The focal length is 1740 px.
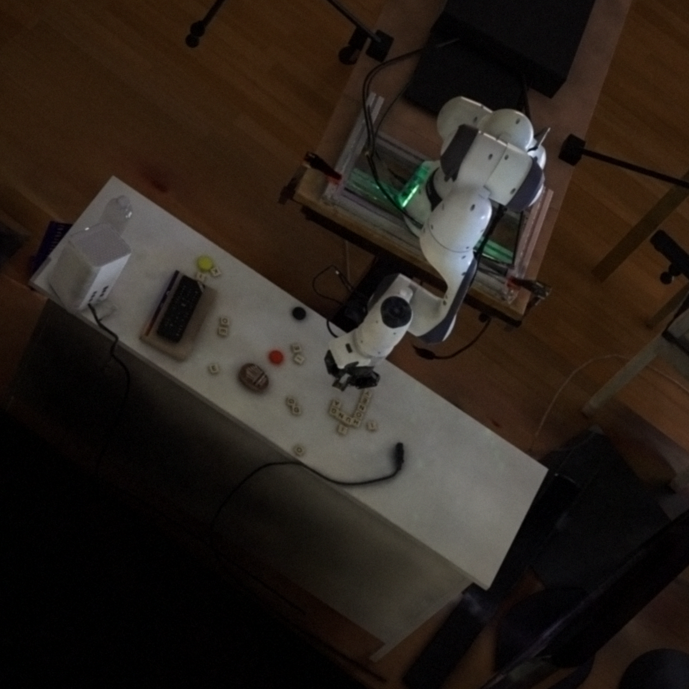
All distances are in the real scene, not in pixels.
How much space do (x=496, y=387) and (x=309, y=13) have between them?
51.32 inches

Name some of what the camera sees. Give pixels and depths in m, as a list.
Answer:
- brown kalimba (251, 380): 3.849 m
- white router box (87, 247): 3.637 m
- black power cable (400, 447): 3.905 m

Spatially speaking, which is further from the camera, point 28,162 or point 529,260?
point 28,162

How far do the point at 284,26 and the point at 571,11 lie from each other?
1.052 metres

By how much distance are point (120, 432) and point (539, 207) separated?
3.774 feet

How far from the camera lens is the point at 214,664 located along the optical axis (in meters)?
4.201

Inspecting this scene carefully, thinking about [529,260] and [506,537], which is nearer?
[506,537]

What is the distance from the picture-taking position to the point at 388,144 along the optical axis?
414.1 cm

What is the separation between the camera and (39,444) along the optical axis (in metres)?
4.254

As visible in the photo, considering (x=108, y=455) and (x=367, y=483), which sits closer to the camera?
(x=367, y=483)

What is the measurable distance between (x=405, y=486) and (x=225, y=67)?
5.559ft

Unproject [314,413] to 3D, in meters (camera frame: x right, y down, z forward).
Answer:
(-0.066, 0.155, 3.892)

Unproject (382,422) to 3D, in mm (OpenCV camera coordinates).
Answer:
(86, 177, 3946)

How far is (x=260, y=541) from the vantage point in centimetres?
418.0

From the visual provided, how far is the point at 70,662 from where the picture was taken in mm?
4074

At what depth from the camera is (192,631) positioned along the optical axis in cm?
422.0

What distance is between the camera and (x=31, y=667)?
13.238ft

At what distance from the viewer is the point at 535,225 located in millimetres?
4194
